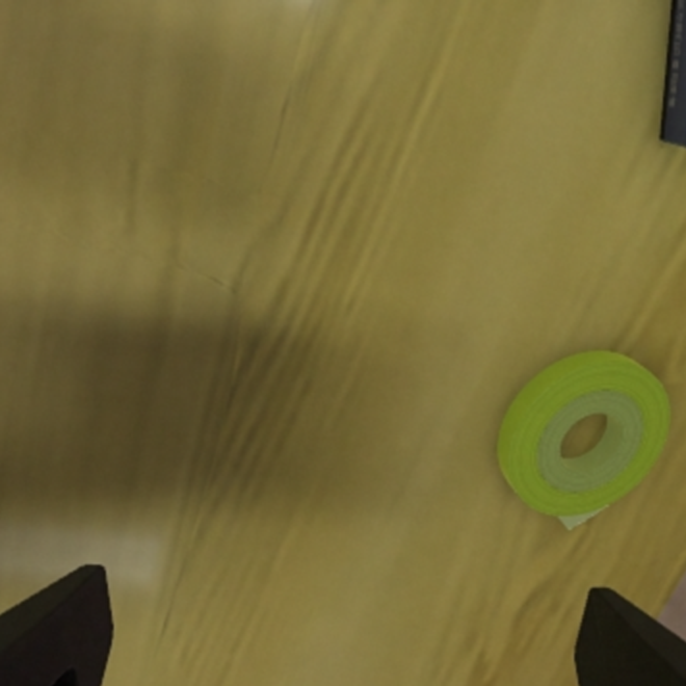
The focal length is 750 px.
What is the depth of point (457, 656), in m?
0.34
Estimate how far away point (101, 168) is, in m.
0.21
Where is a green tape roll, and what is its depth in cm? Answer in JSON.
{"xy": [565, 386], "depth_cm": 27.4}
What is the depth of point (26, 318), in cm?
22.4
